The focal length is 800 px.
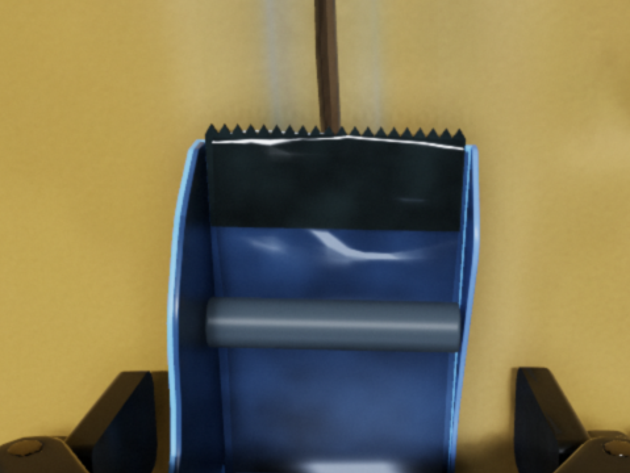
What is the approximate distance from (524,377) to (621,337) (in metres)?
0.03

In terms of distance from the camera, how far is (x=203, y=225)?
6.24 inches

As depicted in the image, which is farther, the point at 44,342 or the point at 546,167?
the point at 44,342

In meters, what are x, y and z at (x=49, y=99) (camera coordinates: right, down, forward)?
(-0.052, -0.027, 0.163)

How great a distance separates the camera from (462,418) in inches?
7.20

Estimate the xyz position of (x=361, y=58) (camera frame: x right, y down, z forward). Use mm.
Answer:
(9, -35, 156)

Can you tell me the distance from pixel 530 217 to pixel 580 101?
25 mm

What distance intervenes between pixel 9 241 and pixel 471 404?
0.351 ft

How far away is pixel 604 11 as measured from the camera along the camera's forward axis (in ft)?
0.49

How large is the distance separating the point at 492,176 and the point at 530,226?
1.4 centimetres

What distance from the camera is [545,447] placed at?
0.14m

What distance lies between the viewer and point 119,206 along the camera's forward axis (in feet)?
0.56

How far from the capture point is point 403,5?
15.2 centimetres

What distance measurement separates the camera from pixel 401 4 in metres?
0.15

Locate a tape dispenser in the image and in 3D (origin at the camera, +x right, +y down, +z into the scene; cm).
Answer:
(379, 308), at (1.3, 1.4, 16.0)

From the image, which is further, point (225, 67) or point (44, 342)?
point (44, 342)

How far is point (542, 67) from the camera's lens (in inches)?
6.05
